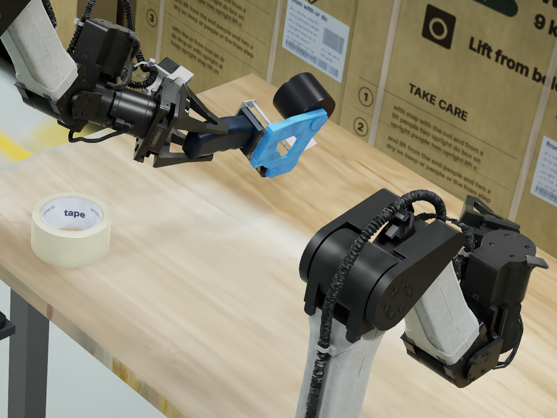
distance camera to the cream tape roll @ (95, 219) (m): 2.11
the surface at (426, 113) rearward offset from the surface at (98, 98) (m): 0.92
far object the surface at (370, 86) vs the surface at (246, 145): surface at (370, 86)
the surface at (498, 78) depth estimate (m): 2.79
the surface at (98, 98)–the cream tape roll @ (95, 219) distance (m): 0.18
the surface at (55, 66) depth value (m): 1.93
